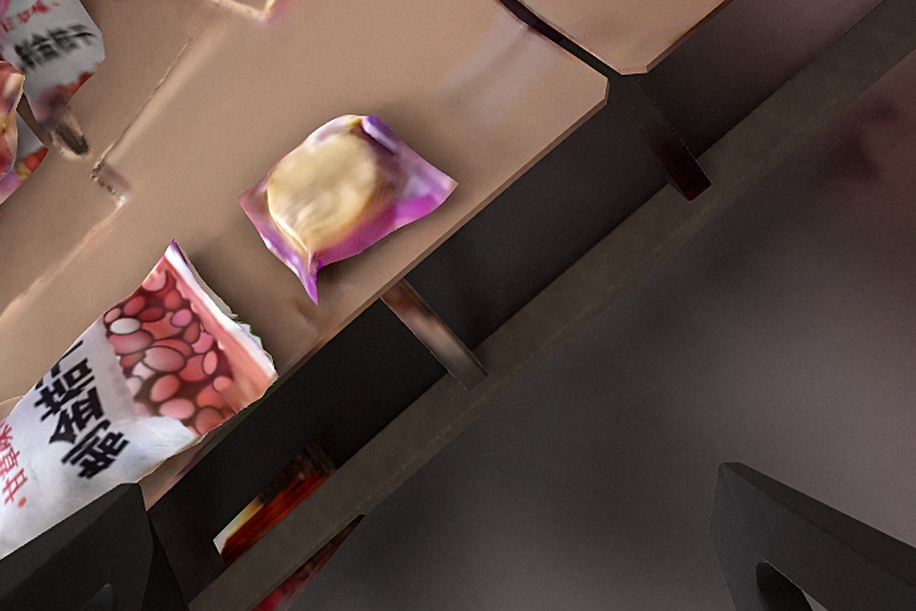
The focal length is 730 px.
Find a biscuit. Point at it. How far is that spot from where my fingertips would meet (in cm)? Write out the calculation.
Where the fingertips would meet: pixel (430, 503), depth ≈ 11.5 cm
Biscuit: pixel (292, 212), depth ≈ 23.2 cm
Ahead = object depth − fingertip depth = 23.2 − 11.5 = 11.7 cm
Right of the fingertips ≈ -4.0 cm
Down from the fingertips ≈ -5.3 cm
Straight-line distance = √(ahead² + right² + down²) = √(11.7² + (-4.0)² + (-5.3)²) = 13.5 cm
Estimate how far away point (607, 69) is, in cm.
62.1
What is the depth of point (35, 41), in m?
0.314
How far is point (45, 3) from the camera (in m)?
0.316
